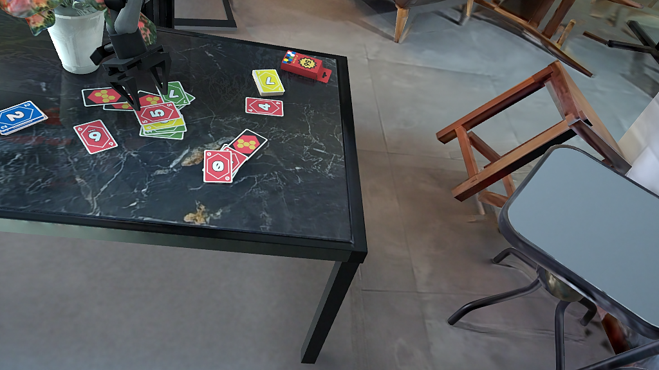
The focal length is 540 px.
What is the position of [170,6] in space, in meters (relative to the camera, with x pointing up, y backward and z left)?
(0.498, -1.506, 0.444)

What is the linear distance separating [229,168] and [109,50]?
324mm

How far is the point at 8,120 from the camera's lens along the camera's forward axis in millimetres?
1050

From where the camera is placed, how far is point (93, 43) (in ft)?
3.74

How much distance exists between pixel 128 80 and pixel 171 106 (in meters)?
0.18

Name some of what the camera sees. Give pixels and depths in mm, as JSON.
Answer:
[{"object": "blue card", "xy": [24, 112], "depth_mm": 1071}, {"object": "yellow card", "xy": [268, 78], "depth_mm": 1302}, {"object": "red cardboard card box", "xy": [306, 62], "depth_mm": 1364}]

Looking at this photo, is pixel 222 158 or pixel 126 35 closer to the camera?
pixel 126 35

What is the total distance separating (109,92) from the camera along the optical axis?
1166 mm

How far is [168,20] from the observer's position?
1535 mm

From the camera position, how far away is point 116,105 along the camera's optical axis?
114.5cm

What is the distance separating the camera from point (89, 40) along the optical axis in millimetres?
1124

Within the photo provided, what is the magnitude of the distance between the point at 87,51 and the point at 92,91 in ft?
0.28

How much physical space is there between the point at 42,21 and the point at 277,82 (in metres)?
0.51

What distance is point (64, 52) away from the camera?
44.80 inches

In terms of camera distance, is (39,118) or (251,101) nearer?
(39,118)

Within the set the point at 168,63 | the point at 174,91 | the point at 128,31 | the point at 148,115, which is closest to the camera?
the point at 128,31

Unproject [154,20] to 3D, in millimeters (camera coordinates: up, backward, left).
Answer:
(467, -1527, 496)

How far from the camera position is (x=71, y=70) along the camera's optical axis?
1.18 m
